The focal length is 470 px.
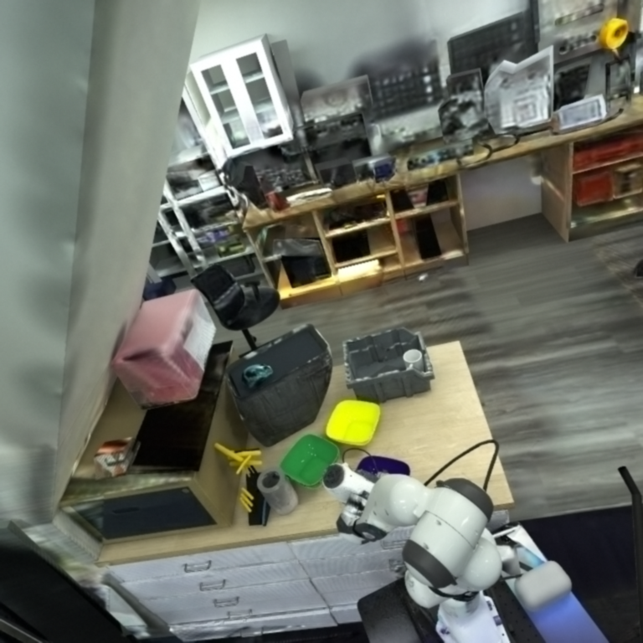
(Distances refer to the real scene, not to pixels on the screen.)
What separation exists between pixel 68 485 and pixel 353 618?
1324mm

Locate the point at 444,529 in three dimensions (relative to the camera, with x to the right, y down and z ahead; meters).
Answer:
(0.234, 0.394, 0.895)

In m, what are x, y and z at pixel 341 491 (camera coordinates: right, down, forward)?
(0.054, 0.463, 1.289)

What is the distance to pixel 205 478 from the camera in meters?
1.649

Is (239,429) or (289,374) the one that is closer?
(289,374)

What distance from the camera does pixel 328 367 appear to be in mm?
1948

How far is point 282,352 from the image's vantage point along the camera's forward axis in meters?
2.030

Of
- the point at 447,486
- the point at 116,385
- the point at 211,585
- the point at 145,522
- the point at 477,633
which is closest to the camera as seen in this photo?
the point at 447,486

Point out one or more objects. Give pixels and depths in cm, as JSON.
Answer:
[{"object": "grey cylinder", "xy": [277, 494], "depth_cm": 166.0}, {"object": "grey plastic bin", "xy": [380, 357], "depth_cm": 216.8}, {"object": "pink white container", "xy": [152, 361], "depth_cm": 178.2}, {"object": "drawer", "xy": [164, 567], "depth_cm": 185.8}, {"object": "dark grey container", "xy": [266, 408], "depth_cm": 188.5}]

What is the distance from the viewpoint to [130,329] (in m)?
1.967

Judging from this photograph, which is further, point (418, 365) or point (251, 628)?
point (251, 628)

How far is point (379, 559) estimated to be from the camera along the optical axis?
177.0 cm

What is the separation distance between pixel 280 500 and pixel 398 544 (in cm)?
45.5

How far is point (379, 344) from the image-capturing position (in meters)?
2.130

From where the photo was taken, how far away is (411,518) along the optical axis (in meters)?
0.960

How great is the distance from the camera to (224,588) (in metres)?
1.940

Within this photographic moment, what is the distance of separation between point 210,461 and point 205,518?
0.701ft

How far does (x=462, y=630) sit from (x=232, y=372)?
1225mm
